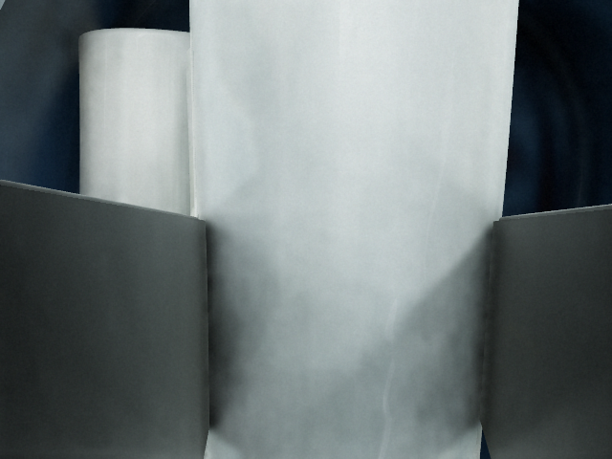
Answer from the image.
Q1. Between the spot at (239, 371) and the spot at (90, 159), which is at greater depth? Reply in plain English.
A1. The spot at (90, 159) is further.

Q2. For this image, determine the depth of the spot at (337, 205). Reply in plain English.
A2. Maybe 64 mm.

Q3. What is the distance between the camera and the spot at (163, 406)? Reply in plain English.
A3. About 56 mm.

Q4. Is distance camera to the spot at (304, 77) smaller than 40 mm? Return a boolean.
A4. False

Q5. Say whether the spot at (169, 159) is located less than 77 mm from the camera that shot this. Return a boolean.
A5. False

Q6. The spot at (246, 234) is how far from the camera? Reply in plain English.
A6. It's 67 mm away.

